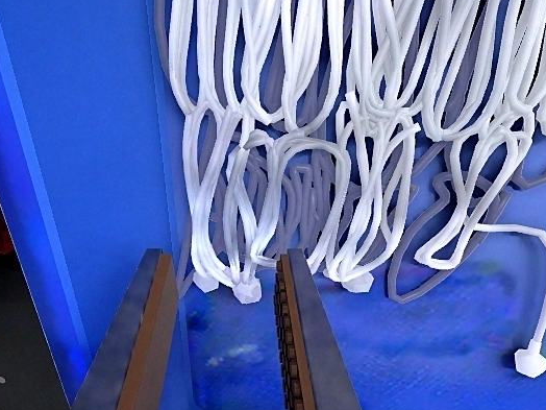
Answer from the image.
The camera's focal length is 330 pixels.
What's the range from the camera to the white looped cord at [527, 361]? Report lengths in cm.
20 centimetres.
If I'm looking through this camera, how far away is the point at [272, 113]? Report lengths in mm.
158 millimetres.
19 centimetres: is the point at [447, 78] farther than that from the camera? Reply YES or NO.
NO.
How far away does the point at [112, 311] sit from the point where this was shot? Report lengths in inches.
5 inches.
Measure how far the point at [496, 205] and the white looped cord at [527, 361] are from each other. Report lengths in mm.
104 millimetres.
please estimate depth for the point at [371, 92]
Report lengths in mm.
149 millimetres.
